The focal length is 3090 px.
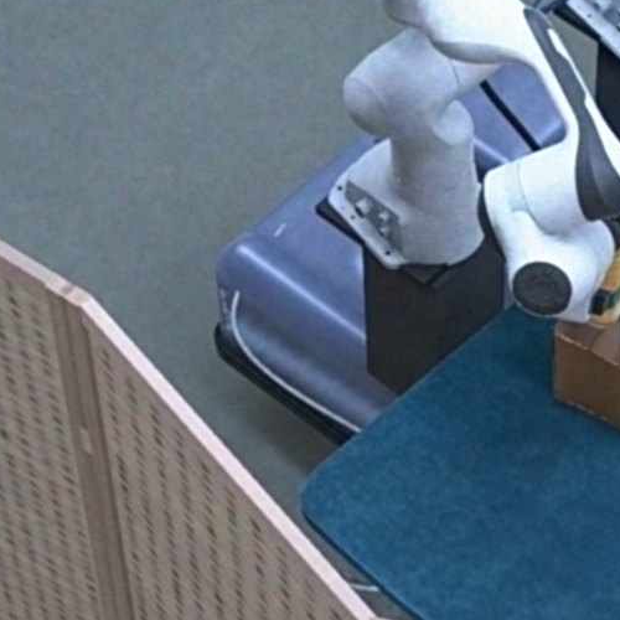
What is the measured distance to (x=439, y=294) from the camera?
421.7 cm

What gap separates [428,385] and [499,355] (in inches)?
4.16

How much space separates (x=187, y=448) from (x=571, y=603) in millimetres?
1102

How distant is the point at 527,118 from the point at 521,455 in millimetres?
552

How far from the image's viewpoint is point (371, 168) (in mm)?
4204

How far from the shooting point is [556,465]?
401.6cm

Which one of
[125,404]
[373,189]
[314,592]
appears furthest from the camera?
[373,189]

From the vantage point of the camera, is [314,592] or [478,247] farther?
[478,247]

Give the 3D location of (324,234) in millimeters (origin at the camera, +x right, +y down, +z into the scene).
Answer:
(22, -114, 4702)

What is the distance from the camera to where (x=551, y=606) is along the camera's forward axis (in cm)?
388.9

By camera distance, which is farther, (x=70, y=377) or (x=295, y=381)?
(x=295, y=381)

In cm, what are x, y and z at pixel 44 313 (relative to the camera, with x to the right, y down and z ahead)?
(-26.1, 0.3, 302.6)

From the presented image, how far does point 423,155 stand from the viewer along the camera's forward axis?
4041 millimetres

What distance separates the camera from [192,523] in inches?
119.18

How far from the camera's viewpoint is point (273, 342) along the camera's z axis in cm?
469.6

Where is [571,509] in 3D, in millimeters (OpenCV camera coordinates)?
(334, 254, 3975)

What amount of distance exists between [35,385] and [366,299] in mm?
1272

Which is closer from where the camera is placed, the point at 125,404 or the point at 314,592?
the point at 314,592

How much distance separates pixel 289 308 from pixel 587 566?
85.9 centimetres

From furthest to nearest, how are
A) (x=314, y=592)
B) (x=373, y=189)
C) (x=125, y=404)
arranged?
1. (x=373, y=189)
2. (x=125, y=404)
3. (x=314, y=592)

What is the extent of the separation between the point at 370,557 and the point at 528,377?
0.349 m

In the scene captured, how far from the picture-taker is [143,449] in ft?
9.971

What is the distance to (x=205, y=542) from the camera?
9.922ft
